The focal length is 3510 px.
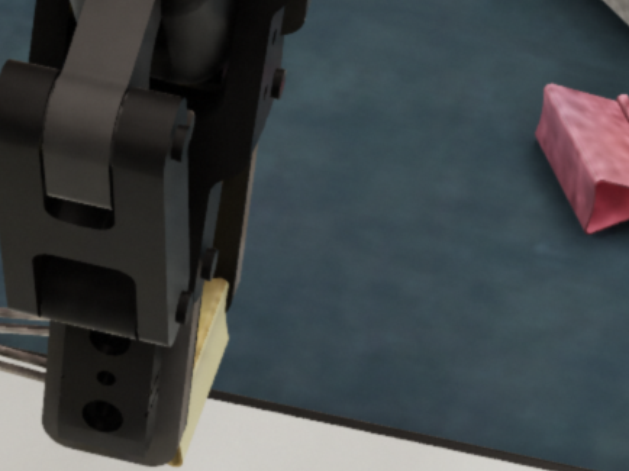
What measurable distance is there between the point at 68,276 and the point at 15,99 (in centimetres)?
4.8

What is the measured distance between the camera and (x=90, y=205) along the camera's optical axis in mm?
480

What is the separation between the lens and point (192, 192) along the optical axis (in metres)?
0.512

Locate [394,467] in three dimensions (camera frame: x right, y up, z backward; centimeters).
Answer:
(1.5, -4.3, -64.5)

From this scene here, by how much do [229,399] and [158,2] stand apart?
191 mm

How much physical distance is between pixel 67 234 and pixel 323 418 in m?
0.178

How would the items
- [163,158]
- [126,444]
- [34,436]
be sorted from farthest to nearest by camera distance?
[34,436] → [126,444] → [163,158]

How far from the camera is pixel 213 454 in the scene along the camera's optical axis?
0.642m

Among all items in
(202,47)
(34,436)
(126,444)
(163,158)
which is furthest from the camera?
(34,436)

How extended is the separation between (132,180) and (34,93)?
17 mm

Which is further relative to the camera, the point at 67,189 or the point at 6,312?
the point at 6,312

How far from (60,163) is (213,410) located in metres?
0.192

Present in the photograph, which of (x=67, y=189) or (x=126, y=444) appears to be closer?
(x=67, y=189)

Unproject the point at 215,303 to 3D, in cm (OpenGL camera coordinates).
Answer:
(-1.6, -1.1, -57.2)

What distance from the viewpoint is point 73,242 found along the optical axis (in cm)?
48.3

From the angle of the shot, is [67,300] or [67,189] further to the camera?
[67,300]

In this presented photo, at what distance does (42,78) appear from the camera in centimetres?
46.2

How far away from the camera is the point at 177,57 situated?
49.4cm

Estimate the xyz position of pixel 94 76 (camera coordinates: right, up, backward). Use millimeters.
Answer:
(-29, 21, -464)

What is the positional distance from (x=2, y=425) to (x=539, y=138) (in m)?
0.146

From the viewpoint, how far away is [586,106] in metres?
0.723

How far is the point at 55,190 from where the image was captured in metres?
0.472

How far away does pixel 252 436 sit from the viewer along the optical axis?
2.123 ft
